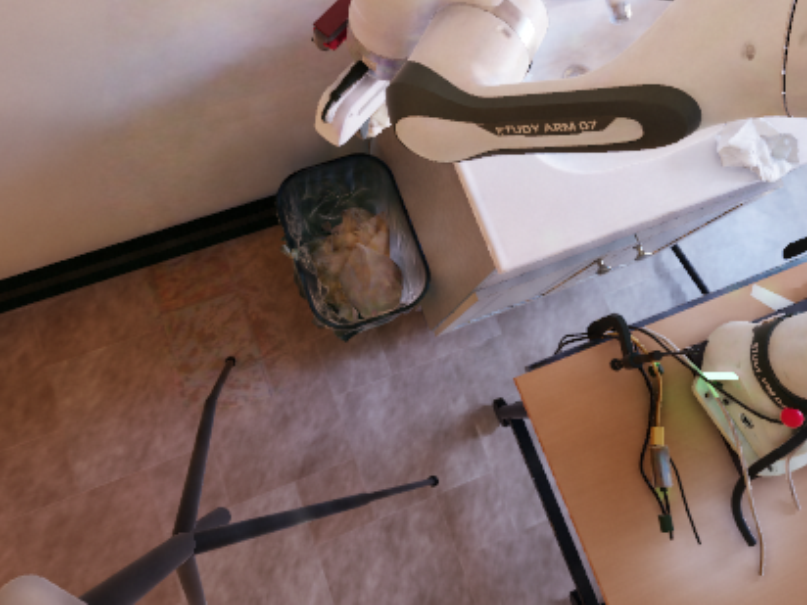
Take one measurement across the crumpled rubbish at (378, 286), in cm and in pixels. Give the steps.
Physical size ~ 14.8 cm
Opposite edges: (342, 269), (399, 297)
Apparent size = sqrt((399 - 342)**2 + (297 - 269)**2) = 64 px
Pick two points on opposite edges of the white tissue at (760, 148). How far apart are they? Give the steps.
Physical size ~ 13.3 cm
Opposite edges: (721, 133), (798, 164)
Apparent size = sqrt((798 - 721)**2 + (164 - 133)**2) = 83 px
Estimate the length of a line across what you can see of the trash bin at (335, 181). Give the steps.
Physical size ~ 37.4 cm
Opposite edges: (317, 164), (381, 324)
Apparent size = sqrt((381 - 317)**2 + (324 - 164)**2) = 172 px
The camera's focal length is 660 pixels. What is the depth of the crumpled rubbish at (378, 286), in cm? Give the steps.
Depth = focal length * physical size / apparent size = 660 * 14.8 / 64 = 152.6 cm
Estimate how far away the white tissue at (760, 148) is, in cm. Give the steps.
Depth = focal length * physical size / apparent size = 660 * 13.3 / 83 = 105.8 cm
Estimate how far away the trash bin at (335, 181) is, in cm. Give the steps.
Depth = focal length * physical size / apparent size = 660 * 37.4 / 172 = 143.5 cm
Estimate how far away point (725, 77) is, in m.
0.432
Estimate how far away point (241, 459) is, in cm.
157.1
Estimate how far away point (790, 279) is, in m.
1.059
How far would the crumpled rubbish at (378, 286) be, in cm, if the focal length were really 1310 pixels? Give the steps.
Depth = focal length * physical size / apparent size = 1310 * 14.8 / 64 = 302.9 cm
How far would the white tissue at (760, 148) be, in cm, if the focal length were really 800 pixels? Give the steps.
Depth = focal length * physical size / apparent size = 800 * 13.3 / 83 = 128.2 cm
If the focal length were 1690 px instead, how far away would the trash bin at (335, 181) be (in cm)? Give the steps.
Depth = focal length * physical size / apparent size = 1690 * 37.4 / 172 = 367.5 cm
